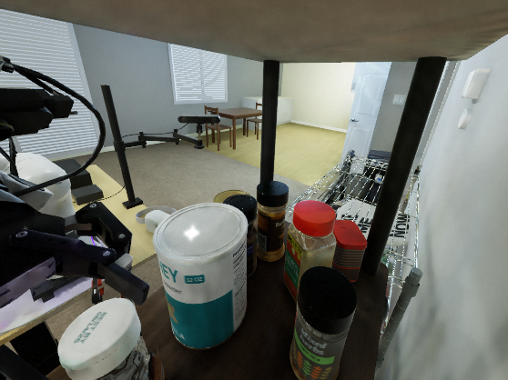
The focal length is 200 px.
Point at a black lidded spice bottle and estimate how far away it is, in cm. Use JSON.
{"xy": [316, 348], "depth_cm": 19.2}
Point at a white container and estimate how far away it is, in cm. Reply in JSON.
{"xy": [193, 295], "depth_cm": 20.9}
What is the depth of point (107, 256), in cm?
16.5
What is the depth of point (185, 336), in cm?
23.7
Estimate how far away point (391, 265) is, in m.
1.202
